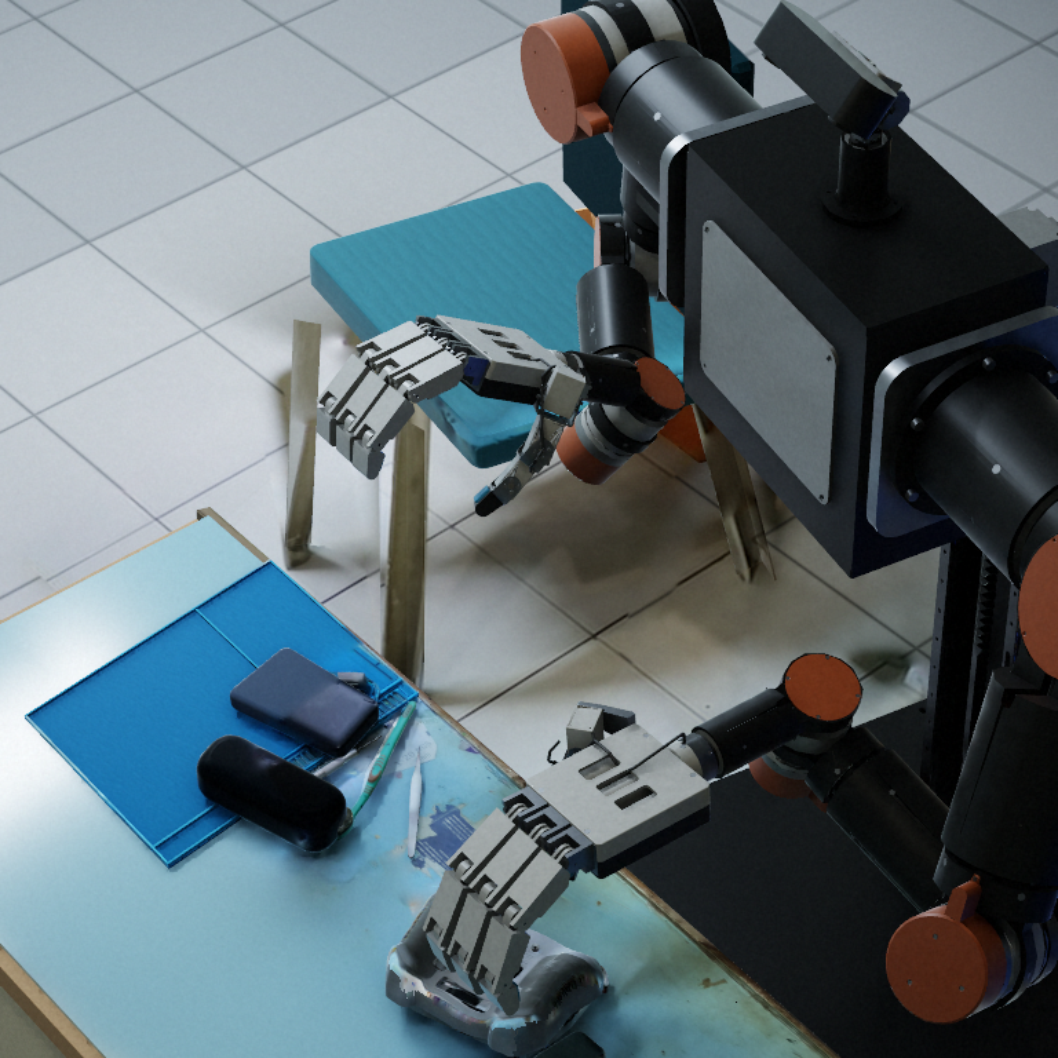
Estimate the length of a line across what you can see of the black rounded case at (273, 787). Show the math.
True span ≈ 6.3 cm
Opposite edges: (254, 823), (287, 761)
Span in the image = √((287 − 254)² + (823 − 761)²) = 70 px
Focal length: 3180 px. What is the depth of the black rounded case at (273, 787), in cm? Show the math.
Distance from the camera = focal length × true span / span in the image = 3180 × 6.3 / 70 = 286.2 cm
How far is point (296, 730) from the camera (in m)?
2.907
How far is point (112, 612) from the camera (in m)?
3.060
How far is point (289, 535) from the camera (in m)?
4.414
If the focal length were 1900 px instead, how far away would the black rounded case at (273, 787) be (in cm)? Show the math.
Distance from the camera = focal length × true span / span in the image = 1900 × 6.3 / 70 = 171.0 cm
